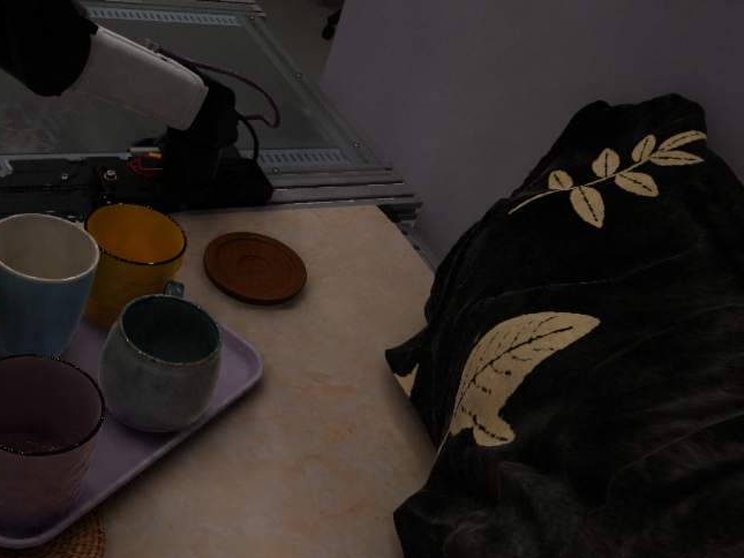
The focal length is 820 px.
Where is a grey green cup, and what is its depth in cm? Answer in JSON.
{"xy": [164, 378], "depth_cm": 61.0}
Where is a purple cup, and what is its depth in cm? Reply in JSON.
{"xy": [14, 444], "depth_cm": 60.6}
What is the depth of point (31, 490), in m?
0.531
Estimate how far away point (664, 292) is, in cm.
51.9
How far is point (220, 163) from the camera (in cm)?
97.1
